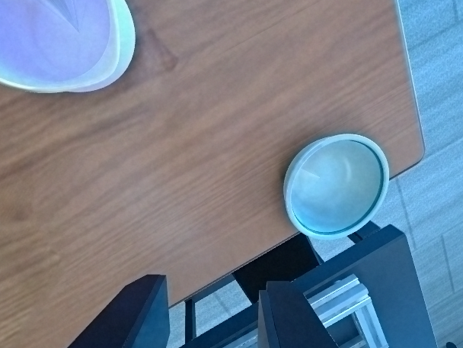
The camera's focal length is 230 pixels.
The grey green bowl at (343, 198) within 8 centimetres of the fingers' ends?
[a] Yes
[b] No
b
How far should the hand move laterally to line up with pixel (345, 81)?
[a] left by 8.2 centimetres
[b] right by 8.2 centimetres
b
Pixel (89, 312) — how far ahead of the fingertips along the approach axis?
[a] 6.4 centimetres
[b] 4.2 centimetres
a
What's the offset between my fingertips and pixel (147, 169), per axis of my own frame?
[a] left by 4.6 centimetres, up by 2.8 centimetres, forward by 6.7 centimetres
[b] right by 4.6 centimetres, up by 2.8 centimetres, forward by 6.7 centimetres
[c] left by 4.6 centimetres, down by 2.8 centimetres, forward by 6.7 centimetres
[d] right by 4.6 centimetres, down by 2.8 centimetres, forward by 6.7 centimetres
a
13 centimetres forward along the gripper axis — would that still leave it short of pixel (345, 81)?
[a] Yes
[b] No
b
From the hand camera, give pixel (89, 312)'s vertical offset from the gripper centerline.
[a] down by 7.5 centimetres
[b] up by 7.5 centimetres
a
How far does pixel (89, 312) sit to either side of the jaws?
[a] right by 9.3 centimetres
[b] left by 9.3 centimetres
b
